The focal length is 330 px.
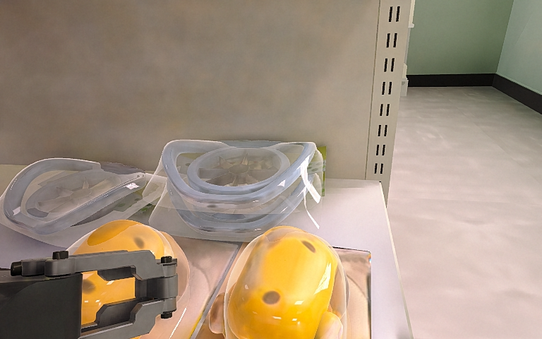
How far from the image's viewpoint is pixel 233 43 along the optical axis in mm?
389

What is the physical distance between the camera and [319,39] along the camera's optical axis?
14.60 inches

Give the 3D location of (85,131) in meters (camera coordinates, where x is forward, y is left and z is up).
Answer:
(0.481, 0.268, 0.055)

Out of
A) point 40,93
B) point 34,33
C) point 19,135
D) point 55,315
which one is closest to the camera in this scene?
point 55,315

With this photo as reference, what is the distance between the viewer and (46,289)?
12.0 cm

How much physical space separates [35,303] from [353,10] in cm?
36.2

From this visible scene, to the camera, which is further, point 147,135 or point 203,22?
point 147,135

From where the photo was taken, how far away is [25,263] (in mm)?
130

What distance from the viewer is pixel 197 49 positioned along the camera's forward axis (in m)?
0.400

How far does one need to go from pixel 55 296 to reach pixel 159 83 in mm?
350

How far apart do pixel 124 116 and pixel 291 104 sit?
0.233 metres

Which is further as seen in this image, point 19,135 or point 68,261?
point 19,135

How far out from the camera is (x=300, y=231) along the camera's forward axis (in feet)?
0.797

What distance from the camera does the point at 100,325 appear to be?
0.146 m

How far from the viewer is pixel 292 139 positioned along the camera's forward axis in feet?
1.410

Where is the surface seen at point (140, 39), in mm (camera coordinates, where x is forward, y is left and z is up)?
(407, 160, 159)

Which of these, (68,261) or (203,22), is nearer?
(68,261)

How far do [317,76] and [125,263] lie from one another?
0.310m

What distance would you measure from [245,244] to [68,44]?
0.346m

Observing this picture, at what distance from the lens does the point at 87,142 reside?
0.489 m

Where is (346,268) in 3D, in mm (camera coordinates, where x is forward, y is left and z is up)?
(293, -67, -87)

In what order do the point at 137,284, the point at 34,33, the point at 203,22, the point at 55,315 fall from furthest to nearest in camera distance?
1. the point at 34,33
2. the point at 203,22
3. the point at 137,284
4. the point at 55,315

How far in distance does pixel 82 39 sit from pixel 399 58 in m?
0.384
